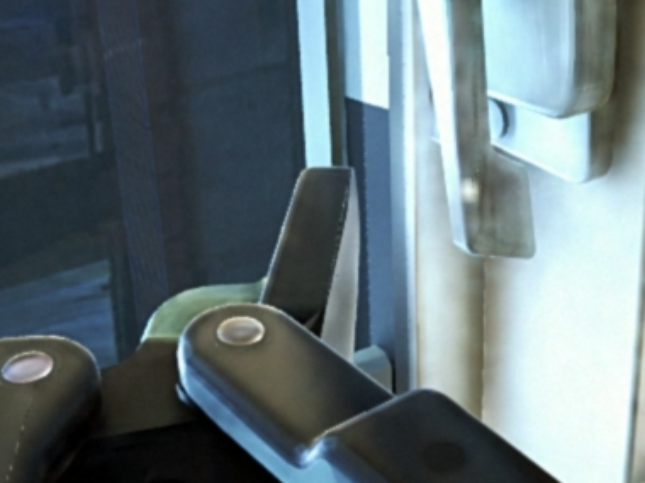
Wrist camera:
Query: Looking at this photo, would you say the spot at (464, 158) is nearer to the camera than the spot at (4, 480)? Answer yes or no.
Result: No.
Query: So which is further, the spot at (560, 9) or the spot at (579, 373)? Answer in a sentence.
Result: My answer is the spot at (579, 373).
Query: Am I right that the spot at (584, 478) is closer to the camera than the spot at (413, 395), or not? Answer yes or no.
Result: No.
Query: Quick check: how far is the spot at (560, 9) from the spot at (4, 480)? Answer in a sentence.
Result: It comes to 7.5 centimetres.
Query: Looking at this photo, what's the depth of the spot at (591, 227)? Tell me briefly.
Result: About 14.7 centimetres.
